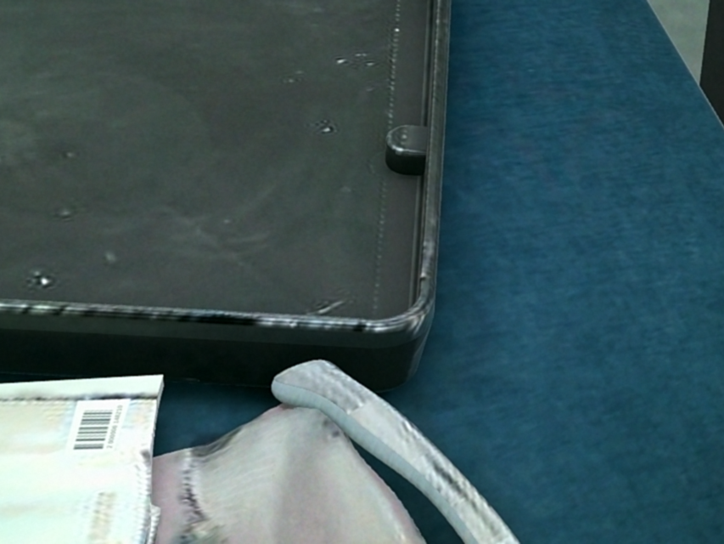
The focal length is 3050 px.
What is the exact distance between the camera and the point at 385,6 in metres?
1.267

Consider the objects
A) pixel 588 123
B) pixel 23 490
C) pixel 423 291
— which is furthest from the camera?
pixel 588 123

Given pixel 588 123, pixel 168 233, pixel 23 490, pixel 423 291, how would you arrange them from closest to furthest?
pixel 23 490
pixel 423 291
pixel 168 233
pixel 588 123

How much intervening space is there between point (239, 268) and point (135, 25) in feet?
0.556

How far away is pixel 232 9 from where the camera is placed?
4.136 feet

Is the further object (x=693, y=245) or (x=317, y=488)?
(x=693, y=245)

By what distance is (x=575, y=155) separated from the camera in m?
1.190

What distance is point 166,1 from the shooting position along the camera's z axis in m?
1.264

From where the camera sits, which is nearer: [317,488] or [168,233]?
[317,488]

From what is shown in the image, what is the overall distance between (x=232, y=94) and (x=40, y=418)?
0.746ft

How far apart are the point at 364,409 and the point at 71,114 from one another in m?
0.241

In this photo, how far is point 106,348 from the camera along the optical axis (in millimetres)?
1057

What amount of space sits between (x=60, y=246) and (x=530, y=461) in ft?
0.665

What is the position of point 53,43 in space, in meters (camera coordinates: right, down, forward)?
(-0.125, -0.092, 1.236)

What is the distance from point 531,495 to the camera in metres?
1.029

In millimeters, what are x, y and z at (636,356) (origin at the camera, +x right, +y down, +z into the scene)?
(98, 30, 1091)

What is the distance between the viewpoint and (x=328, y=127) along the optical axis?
1195mm

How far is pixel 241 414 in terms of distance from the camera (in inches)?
41.65

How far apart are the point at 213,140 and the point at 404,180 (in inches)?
3.06

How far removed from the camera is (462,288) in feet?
3.673

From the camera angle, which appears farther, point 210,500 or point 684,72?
point 684,72

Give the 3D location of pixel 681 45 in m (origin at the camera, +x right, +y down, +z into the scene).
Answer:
(0.271, -0.192, 2.590)

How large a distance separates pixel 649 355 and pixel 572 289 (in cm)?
4.6
